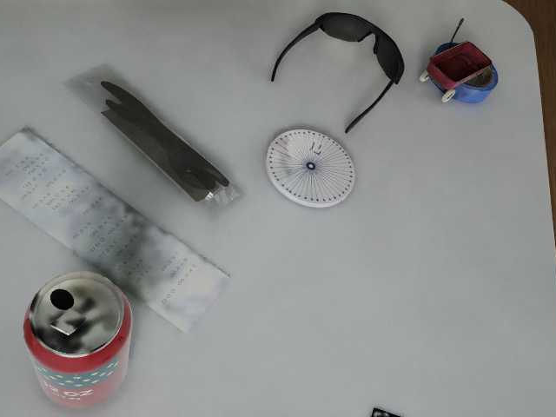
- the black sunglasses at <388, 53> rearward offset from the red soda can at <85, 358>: 39.9 centimetres
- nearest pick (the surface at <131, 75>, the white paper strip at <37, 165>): The white paper strip at <37, 165>
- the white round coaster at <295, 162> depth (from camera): 58.7 centimetres
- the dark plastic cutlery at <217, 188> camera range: 52.3 centimetres
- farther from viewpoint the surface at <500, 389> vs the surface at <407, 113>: The surface at <407, 113>
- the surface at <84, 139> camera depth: 53.9 centimetres
